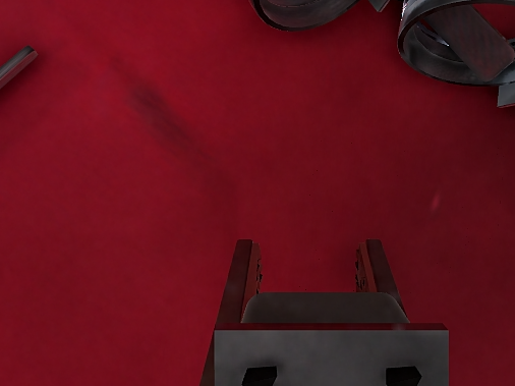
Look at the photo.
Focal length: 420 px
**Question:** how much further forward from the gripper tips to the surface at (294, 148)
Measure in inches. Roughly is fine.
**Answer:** Estimated 3 in.

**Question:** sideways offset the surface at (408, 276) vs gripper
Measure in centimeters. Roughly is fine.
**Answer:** Roughly 5 cm to the right.

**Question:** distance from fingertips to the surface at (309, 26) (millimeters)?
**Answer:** The gap is 115 mm.

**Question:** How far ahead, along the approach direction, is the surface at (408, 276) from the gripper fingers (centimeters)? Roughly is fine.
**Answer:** It's 4 cm.

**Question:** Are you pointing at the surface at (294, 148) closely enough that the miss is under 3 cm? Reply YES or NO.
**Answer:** YES.

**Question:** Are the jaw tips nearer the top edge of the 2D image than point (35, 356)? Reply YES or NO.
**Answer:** YES.

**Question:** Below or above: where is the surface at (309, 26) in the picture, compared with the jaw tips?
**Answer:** The surface at (309, 26) appears above the jaw tips in the picture.

